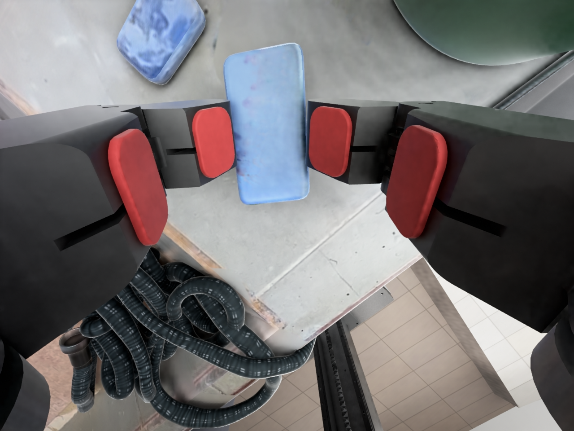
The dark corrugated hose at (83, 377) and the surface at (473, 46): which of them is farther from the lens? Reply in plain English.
Of the dark corrugated hose at (83, 377) and the surface at (473, 46), the one with the larger depth is the dark corrugated hose at (83, 377).

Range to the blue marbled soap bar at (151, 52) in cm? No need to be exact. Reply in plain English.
The estimated depth of the blue marbled soap bar at (151, 52) from the camera is 19 cm.

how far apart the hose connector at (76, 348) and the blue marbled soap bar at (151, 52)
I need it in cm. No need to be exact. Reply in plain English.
The distance from the hose connector at (76, 348) to the blue marbled soap bar at (151, 52) is 37 cm.

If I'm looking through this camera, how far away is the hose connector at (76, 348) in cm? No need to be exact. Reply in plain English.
The z-distance from the camera to the hose connector at (76, 348) is 31 cm.

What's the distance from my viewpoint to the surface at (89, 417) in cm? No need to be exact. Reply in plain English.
The camera sees the surface at (89, 417) at a depth of 43 cm.

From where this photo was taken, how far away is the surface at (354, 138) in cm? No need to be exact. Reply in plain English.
The depth of the surface at (354, 138) is 11 cm.

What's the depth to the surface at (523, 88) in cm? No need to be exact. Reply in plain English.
The camera's distance to the surface at (523, 88) comes out to 21 cm.

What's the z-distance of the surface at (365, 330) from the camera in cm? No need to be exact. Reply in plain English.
From where the picture was taken, the surface at (365, 330) is about 150 cm away.

